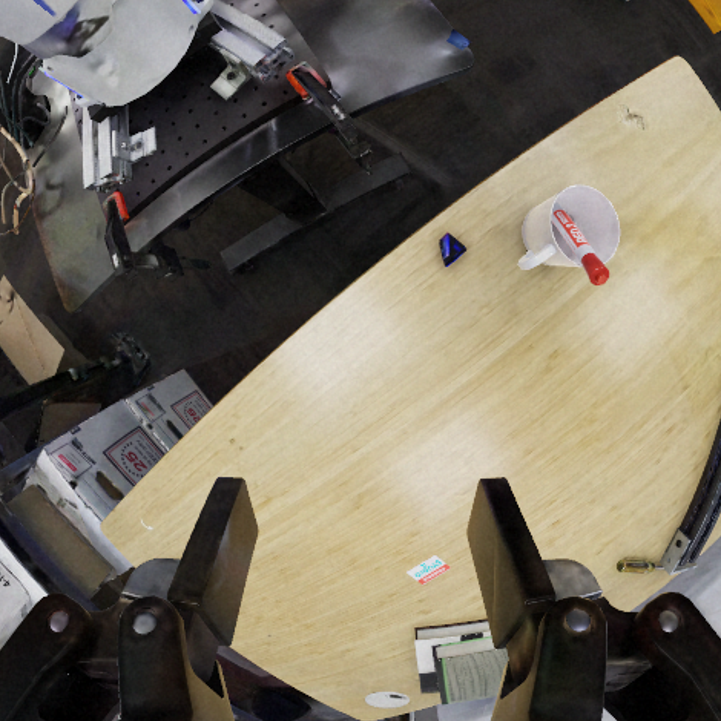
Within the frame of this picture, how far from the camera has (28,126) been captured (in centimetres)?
31.8

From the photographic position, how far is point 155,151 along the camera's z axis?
1.052 ft

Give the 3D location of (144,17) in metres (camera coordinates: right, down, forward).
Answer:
(-0.187, -0.296, 0.175)

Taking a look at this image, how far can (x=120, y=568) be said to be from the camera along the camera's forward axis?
63.1 centimetres

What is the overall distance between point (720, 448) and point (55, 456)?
122.6 cm

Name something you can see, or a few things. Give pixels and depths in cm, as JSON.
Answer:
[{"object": "book", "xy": [427, 669], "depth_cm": 46.0}]

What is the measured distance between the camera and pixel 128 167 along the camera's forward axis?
1.046 feet

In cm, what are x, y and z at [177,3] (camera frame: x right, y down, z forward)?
(-17.0, -32.9, 19.1)

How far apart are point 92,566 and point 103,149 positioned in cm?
84.5

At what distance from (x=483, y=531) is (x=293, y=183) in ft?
2.335

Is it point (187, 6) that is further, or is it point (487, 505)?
point (187, 6)

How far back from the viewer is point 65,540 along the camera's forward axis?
577 millimetres

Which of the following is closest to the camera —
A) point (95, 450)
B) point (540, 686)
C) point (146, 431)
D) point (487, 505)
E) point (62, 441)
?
point (540, 686)

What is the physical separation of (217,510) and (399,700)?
0.837 meters

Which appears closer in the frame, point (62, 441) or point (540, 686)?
point (540, 686)

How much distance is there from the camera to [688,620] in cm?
3.3

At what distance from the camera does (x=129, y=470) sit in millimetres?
757

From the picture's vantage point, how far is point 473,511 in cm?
8.6
